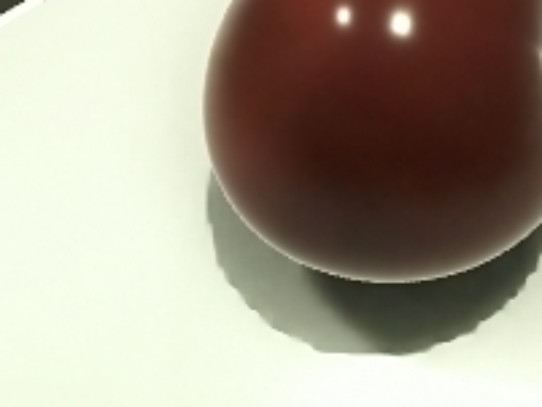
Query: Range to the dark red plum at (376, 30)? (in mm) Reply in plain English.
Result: Around 140 millimetres.
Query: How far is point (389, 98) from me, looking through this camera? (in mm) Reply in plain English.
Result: 140 millimetres.
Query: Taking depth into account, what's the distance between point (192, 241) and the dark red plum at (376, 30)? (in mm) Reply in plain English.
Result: Looks like 59 millimetres.
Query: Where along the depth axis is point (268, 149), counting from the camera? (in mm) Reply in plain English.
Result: Roughly 150 millimetres from the viewpoint.
